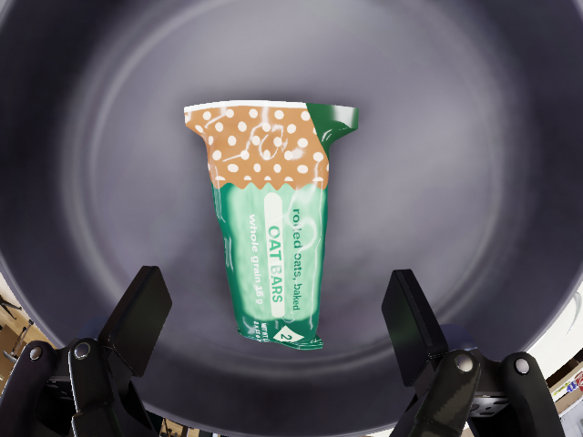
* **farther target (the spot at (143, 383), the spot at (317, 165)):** The spot at (143, 383).
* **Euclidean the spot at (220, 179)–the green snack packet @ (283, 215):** 2.4 centimeters.
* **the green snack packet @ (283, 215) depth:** 9.0 centimeters.
